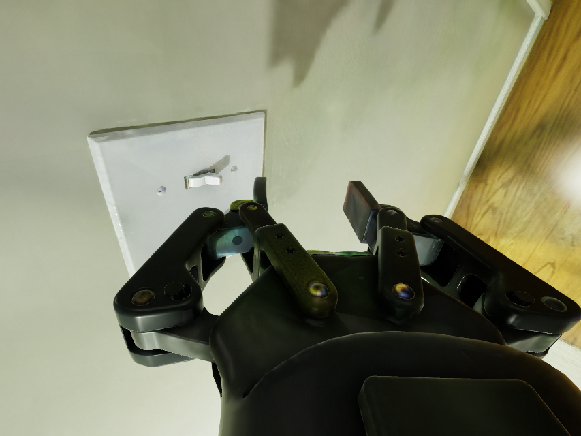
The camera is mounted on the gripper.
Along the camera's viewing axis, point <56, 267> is 15 centimeters out.
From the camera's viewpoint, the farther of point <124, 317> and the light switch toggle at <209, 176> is the light switch toggle at <209, 176>.
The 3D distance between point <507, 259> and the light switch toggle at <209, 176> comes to 17 centimeters.
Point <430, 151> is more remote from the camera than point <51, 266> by 49 centimeters.
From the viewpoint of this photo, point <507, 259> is 10 centimeters away.
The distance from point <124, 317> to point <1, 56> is 12 centimeters.
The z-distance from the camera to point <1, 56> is 10 centimeters.
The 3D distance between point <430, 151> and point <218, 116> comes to 58 centimeters.
